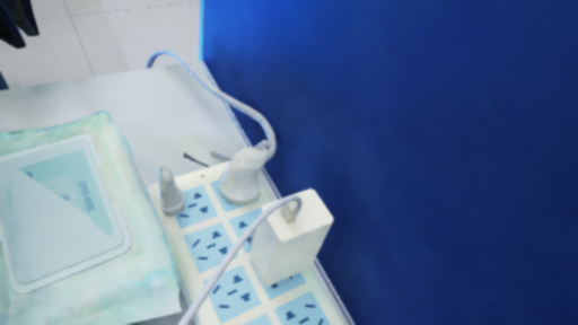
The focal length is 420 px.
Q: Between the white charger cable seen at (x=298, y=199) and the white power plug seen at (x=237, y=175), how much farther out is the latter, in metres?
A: 0.106
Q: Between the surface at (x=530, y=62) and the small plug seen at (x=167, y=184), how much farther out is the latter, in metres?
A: 0.155
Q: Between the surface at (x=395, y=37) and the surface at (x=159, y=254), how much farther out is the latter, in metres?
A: 0.078
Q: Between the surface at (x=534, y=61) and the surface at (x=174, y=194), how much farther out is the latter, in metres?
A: 0.172
